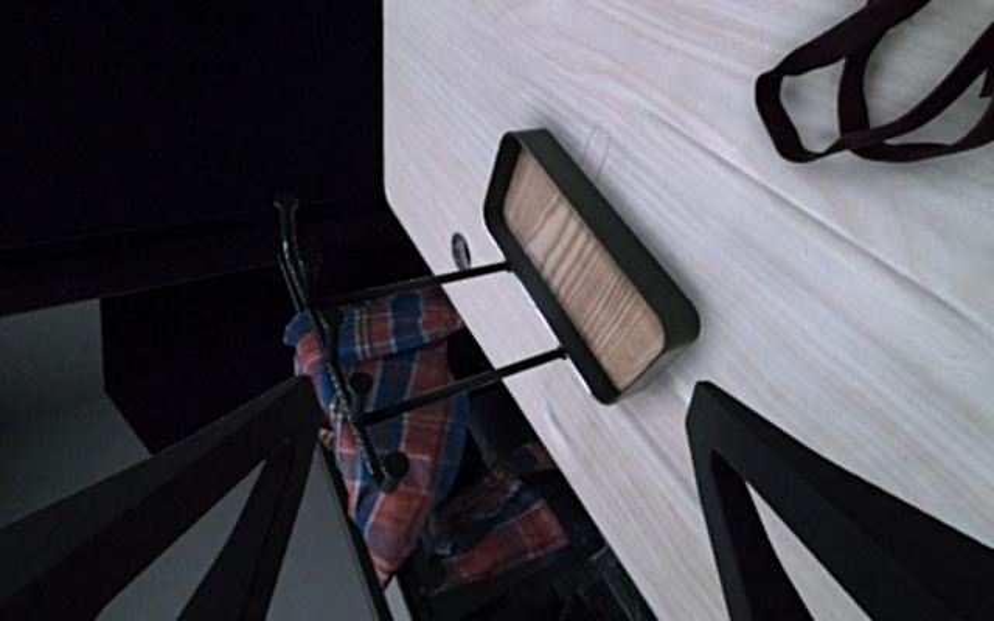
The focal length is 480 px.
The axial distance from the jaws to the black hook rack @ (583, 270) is 0.227 m.
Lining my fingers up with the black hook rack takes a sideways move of 0.053 m to the right.
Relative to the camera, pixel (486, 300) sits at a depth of 0.524 m.
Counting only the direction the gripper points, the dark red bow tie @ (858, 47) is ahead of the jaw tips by 0.114 m.
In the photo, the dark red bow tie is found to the right of the gripper.
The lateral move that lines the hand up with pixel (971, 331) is 0.171 m to the right.
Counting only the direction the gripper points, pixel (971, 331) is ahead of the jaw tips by 0.067 m.
